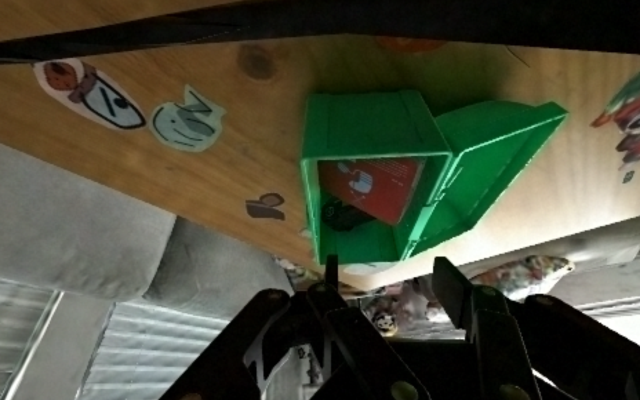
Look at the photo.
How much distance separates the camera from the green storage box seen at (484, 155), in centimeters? 20.9
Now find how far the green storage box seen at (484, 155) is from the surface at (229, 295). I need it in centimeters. 125.4
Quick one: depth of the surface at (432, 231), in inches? 10.0
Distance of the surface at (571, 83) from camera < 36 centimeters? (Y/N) Y
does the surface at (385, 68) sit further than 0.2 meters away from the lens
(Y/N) N
